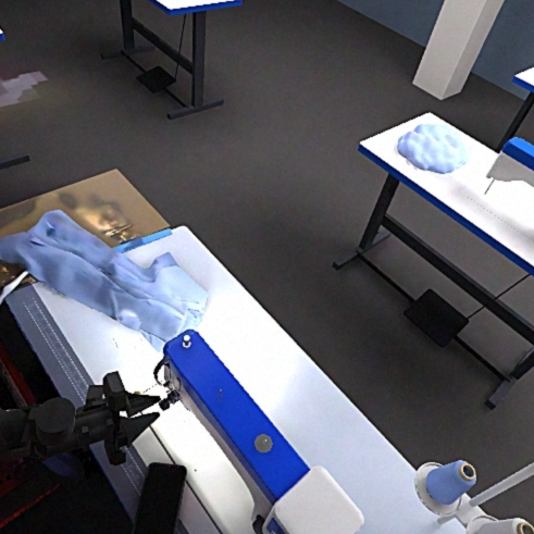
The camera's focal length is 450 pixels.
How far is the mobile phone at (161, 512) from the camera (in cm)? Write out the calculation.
Actual size ~ 8.1 cm
Edges: (138, 507), (179, 517)
Size in pixels = sqrt((179 - 138)**2 + (517 - 507)**2) = 42 px
Distance = focal length * actual size / size in pixels = 450 * 8.1 / 42 = 86.8 cm
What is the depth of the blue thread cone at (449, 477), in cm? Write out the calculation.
Actual size ~ 5.7 cm
Edges: (445, 465), (457, 498)
Size in pixels = sqrt((457 - 445)**2 + (498 - 465)**2) = 35 px
Distance = focal length * actual size / size in pixels = 450 * 5.7 / 35 = 73.3 cm
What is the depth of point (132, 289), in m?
1.166
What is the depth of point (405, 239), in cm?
227.0
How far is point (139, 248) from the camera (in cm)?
129.9
